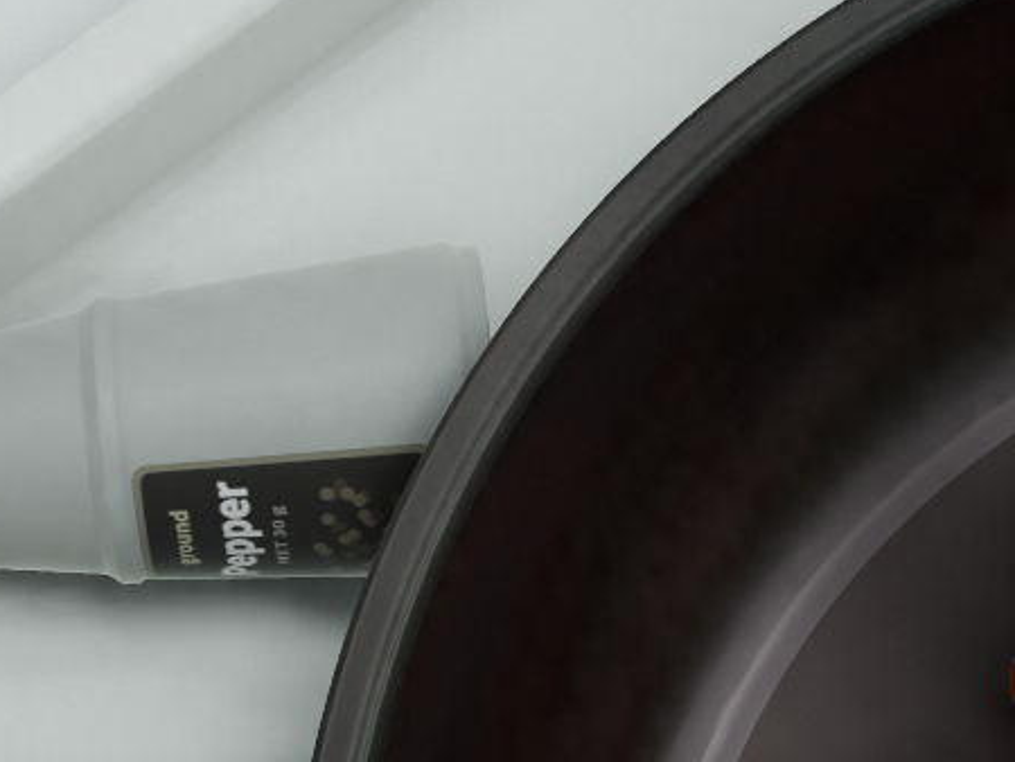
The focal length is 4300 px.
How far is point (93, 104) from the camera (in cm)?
56.2
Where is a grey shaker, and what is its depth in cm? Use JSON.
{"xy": [249, 461], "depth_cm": 53.0}
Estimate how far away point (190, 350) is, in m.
0.534
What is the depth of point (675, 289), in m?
0.530
